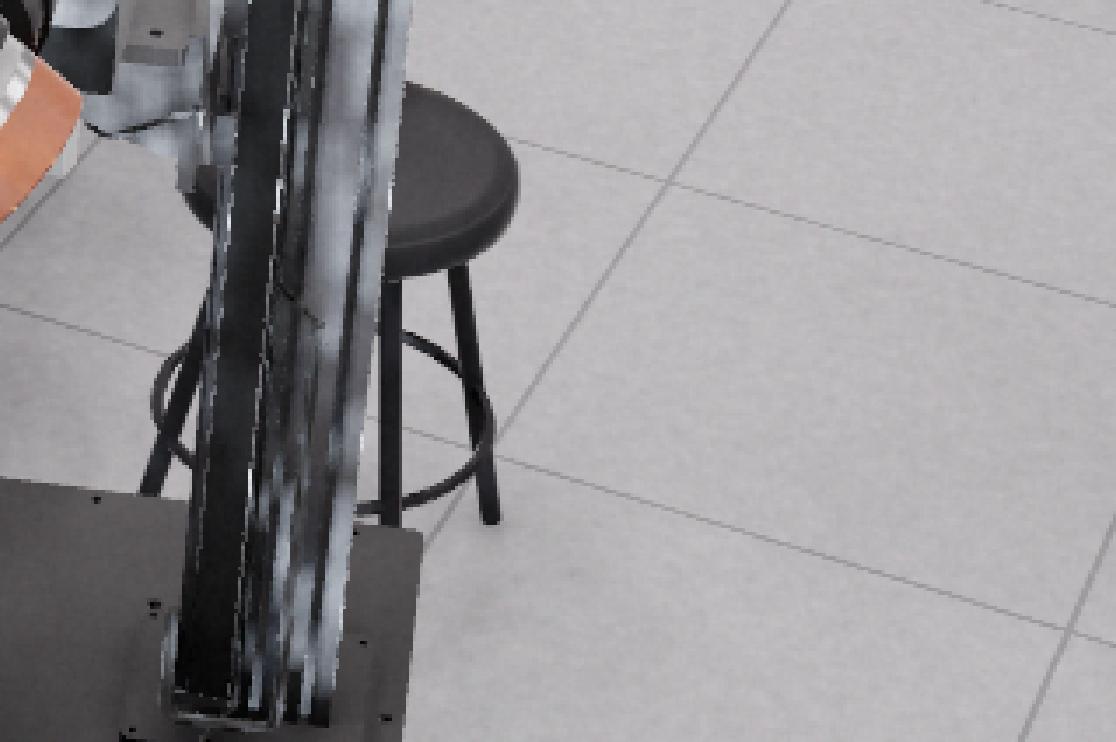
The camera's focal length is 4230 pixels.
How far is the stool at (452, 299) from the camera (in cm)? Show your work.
Physical size ~ 37.2 cm
Opposite edges: (429, 503), (475, 108)
Size in the image = sqrt((475 - 429)**2 + (503 - 108)**2) = 398 px
Depth = focal length * physical size / size in the image = 4230 * 37.2 / 398 = 395.4 cm
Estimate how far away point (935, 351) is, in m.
4.516
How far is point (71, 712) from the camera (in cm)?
336.8
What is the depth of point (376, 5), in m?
2.994
